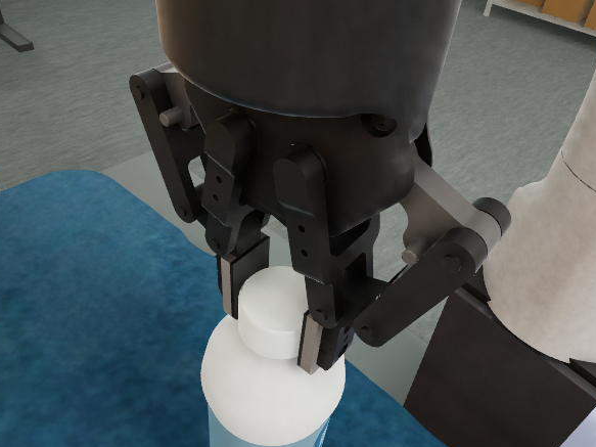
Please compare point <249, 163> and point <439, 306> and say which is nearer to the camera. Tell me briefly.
Point <249, 163> is closest.
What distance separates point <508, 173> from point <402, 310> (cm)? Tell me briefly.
About 199.6 cm apart.
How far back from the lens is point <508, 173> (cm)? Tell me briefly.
195.8 cm, roughly.
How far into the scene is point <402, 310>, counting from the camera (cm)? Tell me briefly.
The camera is 14.5 cm from point <402, 310>.
